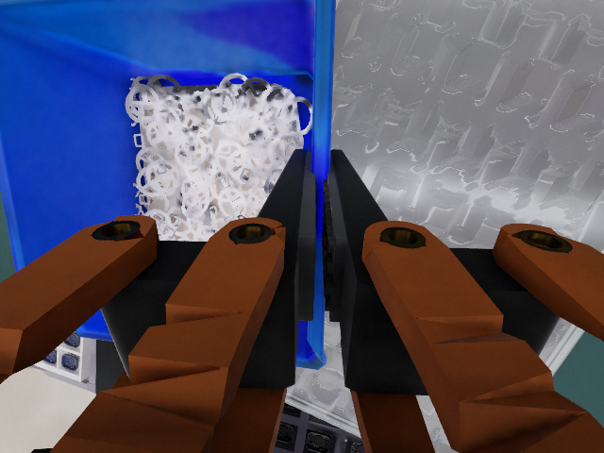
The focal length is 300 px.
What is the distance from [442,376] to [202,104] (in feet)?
0.486

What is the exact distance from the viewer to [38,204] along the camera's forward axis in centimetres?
11.3

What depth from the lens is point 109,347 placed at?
2.641 feet

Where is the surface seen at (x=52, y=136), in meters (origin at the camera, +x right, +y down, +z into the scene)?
(-0.097, -0.035, 0.115)

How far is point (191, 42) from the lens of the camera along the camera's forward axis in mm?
109

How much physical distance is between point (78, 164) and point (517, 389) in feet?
0.513

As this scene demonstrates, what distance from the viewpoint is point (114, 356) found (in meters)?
0.808

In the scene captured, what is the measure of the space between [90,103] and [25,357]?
0.454ft

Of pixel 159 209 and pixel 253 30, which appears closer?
pixel 253 30

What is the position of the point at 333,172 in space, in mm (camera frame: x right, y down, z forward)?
(9, -16, 85)

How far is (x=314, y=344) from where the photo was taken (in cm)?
9.4

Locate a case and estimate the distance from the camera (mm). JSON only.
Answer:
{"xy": [313, 439], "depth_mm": 611}

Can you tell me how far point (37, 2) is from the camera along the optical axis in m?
0.089

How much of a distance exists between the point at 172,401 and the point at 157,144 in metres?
0.152

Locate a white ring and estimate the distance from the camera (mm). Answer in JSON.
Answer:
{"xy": [205, 95], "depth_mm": 135}

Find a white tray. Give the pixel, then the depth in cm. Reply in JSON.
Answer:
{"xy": [85, 360], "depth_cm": 86.0}

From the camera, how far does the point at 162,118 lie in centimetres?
14.1

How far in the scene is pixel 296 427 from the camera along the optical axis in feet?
2.027

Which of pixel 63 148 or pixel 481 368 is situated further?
pixel 63 148
